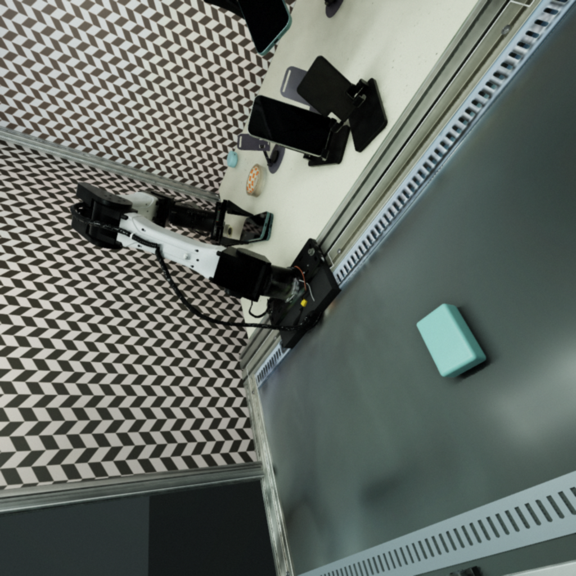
Q1. I'd like the distance from the camera to the teal box @ (454, 334). A rough figure will do. Write numbers in words.
A1. fourteen inches

Q2. Out of the spot at (489, 355) and the dark phone stand @ (279, 150), which one is the farther away?
A2. the dark phone stand @ (279, 150)

Q3. What is the depth value of the spot at (151, 115)? A rough figure will do. Write numbers in words.
A3. forty-four inches

Q4. Report the depth value at the spot at (7, 279). A rough figure will do. Write numbers in words.
A4. thirty inches

Q5. depth check: the small black phone @ (316, 133) vs the spot at (1, 240), which is farther
A5. the spot at (1, 240)

